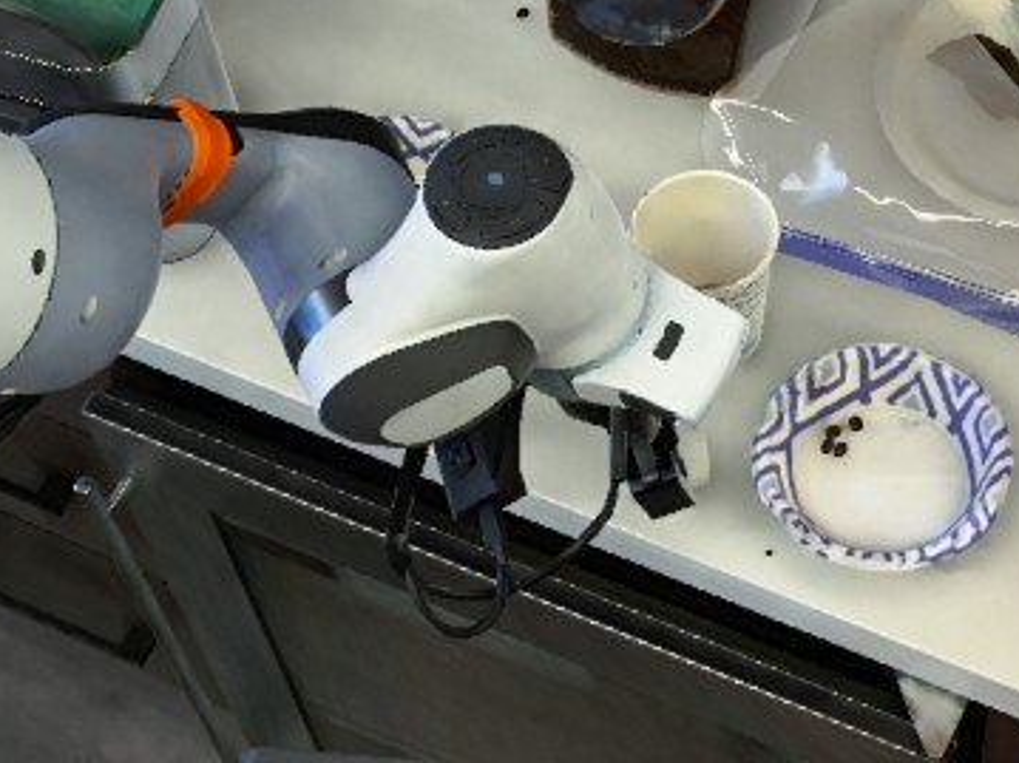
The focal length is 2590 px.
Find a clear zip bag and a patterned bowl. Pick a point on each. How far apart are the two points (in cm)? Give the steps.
Clear zip bag: pixel (986, 197), depth ≈ 157.3 cm
Patterned bowl: pixel (867, 503), depth ≈ 155.2 cm
Difference in the image plane ≈ 20.0 cm
Depth difference = 157.3 − 155.2 = 2.1 cm
Straight-line distance = √(difference in the image plane² + depth difference²) = √(20.0² + 2.1²) = 20.1 cm
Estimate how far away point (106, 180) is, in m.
1.107
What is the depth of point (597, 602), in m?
1.598
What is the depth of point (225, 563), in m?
1.834
